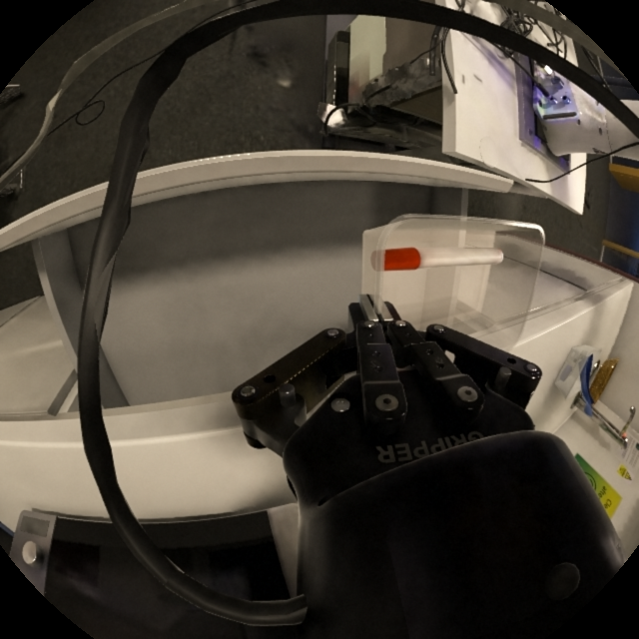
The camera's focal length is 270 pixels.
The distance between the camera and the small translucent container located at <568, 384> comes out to 37.1 centimetres.
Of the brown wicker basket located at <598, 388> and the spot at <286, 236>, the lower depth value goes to the spot at <286, 236>.
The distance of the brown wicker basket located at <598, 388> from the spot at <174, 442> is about 139.5 centimetres.
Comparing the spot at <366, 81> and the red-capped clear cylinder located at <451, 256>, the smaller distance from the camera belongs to the red-capped clear cylinder located at <451, 256>.
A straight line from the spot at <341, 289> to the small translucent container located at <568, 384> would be 50.8 centimetres long.
